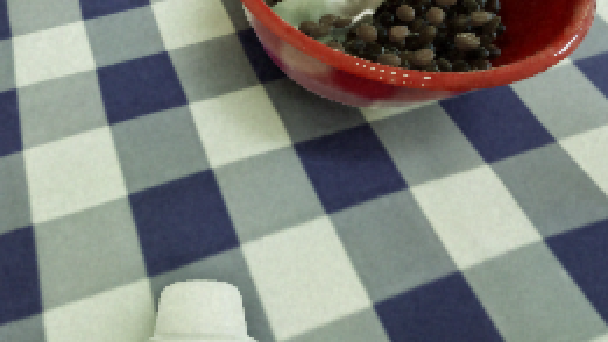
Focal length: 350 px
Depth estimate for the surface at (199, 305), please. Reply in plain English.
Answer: The depth is 10.8 cm.
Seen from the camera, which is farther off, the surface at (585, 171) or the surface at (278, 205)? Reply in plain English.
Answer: The surface at (585, 171) lies farther out.
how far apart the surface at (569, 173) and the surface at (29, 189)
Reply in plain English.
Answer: approx 26.4 cm
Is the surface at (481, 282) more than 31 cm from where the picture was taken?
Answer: No
